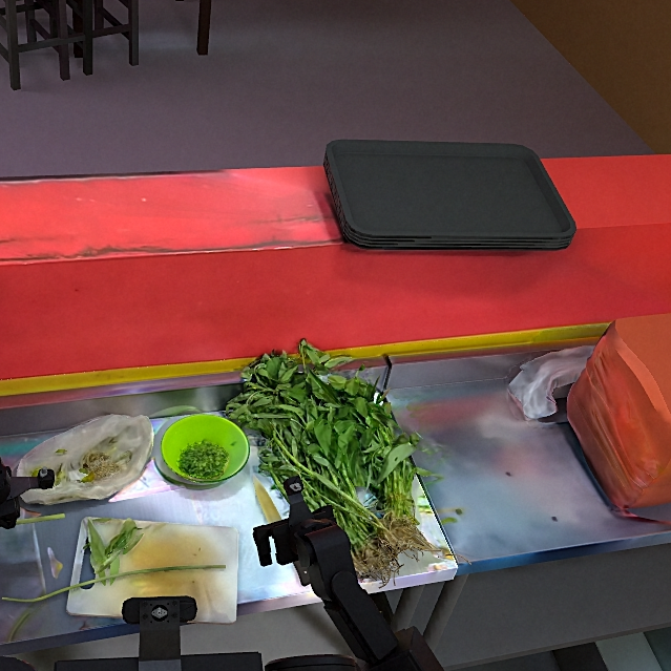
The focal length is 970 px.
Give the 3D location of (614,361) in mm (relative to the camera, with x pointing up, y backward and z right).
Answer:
(-54, -2040, 571)

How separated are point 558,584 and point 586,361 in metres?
0.663

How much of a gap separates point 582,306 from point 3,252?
1.300 meters

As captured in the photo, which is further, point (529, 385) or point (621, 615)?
point (621, 615)

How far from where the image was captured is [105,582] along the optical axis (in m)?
1.750

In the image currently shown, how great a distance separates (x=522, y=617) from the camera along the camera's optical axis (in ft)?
8.152

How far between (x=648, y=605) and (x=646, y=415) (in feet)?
2.795

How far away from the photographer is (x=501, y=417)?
2243mm

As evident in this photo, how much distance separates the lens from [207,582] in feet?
5.870

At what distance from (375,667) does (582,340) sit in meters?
1.125

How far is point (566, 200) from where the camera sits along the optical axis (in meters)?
2.175

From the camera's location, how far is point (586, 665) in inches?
103.17

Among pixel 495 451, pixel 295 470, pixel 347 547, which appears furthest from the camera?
pixel 495 451

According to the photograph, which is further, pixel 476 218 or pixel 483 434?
pixel 483 434

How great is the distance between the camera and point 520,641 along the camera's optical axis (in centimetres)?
243.4

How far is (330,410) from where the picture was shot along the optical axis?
6.644 feet

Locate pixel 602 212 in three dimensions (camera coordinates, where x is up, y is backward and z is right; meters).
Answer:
(0.267, -2.160, 0.577)

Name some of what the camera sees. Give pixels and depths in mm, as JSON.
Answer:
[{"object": "cutting board", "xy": [186, 544], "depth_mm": 1842}, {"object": "dark serving tray", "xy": [410, 179], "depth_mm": 2076}, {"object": "open plastic bag", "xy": [77, 480], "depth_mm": 1918}, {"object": "lime green bowl", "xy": [172, 453], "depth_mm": 1978}, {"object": "orange-red box", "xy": [655, 418], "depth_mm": 1921}]
